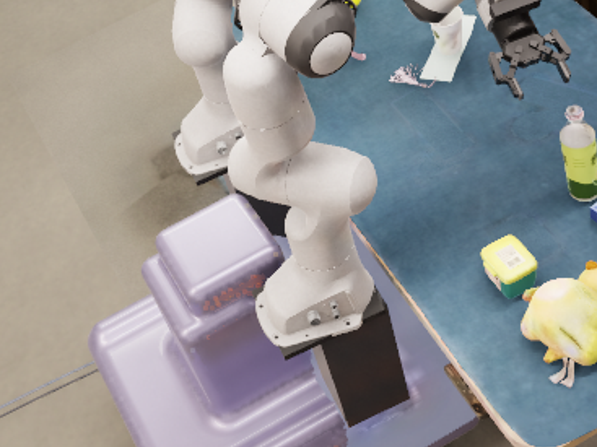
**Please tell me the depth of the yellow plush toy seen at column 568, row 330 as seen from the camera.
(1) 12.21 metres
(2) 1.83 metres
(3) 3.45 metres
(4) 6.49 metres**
(2)

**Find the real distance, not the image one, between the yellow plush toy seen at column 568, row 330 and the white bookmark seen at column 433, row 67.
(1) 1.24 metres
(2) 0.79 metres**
(2)

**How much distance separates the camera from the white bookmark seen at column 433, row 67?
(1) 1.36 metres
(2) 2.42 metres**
(2)

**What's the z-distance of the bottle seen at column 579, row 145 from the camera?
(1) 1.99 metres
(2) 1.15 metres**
(1)

